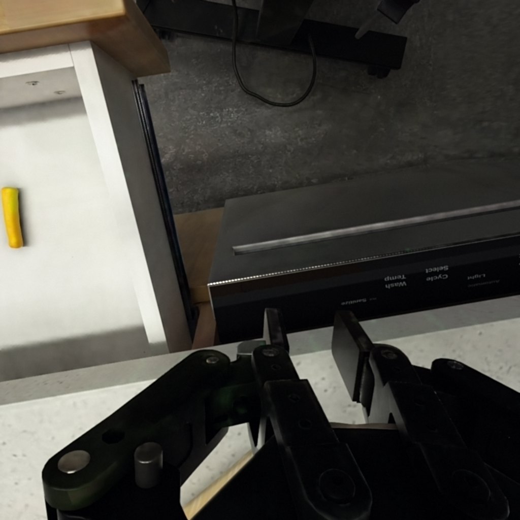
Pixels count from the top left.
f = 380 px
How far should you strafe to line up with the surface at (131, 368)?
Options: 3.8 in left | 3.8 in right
3.8 in left
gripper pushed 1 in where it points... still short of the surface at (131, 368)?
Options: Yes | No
Yes
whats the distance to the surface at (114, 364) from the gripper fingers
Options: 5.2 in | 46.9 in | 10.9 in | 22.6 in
5.2 in
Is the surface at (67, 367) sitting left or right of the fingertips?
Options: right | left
left
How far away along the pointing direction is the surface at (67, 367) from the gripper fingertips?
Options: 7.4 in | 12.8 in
7.4 in
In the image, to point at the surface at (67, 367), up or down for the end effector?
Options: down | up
down
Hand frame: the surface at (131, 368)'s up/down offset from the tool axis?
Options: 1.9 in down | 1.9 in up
1.9 in down
